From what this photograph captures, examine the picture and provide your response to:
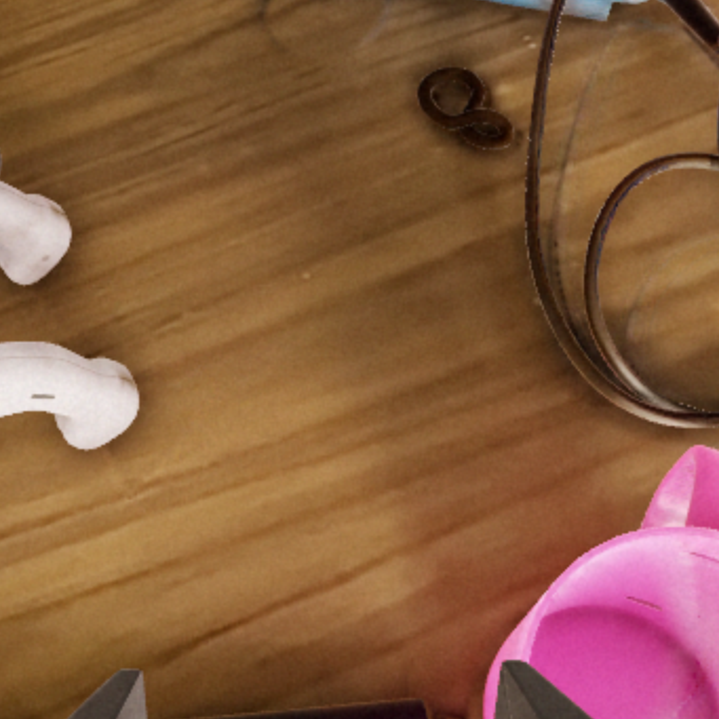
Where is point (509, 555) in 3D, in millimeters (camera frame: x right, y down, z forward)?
(53, 70, 314)

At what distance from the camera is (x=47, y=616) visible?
11.93 inches

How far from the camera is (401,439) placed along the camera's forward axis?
333mm

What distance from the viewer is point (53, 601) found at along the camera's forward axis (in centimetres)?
30.5

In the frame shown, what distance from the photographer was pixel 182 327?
0.35 metres

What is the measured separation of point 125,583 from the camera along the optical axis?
30.9cm

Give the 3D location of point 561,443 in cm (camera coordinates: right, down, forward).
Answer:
(7.4, 3.2, 33.2)

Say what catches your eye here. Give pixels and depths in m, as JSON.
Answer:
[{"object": "dark brown hair tie", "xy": [504, 140], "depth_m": 0.384}]

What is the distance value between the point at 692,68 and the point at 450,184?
0.12 meters

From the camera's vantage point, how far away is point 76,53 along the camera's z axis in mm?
413

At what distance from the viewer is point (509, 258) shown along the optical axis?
36.6 centimetres

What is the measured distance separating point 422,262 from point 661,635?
165mm

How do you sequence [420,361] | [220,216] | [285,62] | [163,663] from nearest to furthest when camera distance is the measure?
[163,663] < [420,361] < [220,216] < [285,62]

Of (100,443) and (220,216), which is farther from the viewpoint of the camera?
(220,216)

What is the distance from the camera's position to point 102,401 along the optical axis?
1.003ft

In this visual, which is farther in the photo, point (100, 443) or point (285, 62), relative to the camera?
point (285, 62)

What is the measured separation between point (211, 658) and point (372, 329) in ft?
0.46

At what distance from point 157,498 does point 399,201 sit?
160 millimetres
